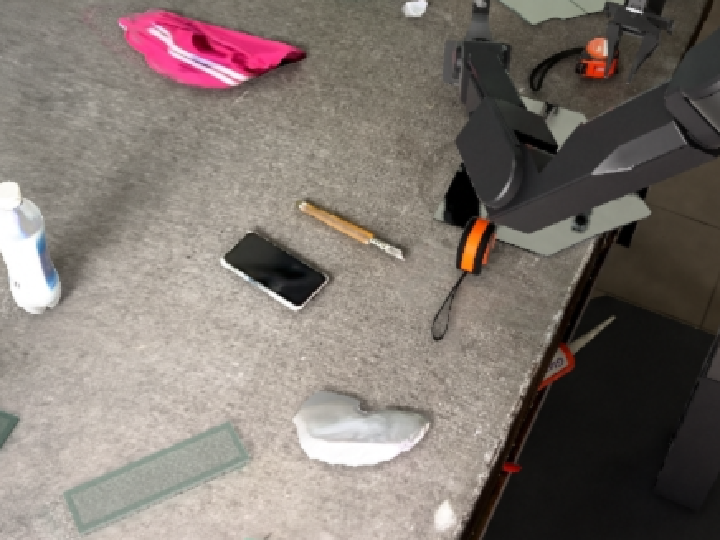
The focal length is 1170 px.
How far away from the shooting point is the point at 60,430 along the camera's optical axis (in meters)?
1.474

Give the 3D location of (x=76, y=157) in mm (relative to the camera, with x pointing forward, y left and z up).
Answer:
(1775, 434, 172)

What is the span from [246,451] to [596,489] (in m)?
0.788

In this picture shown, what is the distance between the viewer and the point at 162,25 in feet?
6.336

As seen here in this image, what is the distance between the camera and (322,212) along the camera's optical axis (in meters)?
1.701

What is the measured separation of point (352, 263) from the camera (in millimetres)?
1659

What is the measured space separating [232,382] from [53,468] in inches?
9.82

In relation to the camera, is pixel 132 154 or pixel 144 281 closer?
pixel 144 281

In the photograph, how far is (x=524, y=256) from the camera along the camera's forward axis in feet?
5.495

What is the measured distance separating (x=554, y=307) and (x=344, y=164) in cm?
39.5

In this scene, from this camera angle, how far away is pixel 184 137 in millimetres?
1807

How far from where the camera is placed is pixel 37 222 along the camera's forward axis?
1466mm

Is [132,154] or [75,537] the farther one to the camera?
[132,154]

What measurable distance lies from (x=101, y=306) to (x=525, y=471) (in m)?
0.828

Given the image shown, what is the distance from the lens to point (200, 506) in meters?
1.414

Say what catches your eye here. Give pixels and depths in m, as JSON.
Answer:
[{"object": "water bottle", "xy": [32, 266], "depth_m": 1.508}, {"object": "small glass strip", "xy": [101, 507], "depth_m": 1.403}, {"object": "pink cloth", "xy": [170, 52], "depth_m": 1.906}]

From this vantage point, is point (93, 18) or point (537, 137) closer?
point (537, 137)

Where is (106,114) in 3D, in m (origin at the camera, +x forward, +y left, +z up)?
(1.836, 0.401, 0.246)
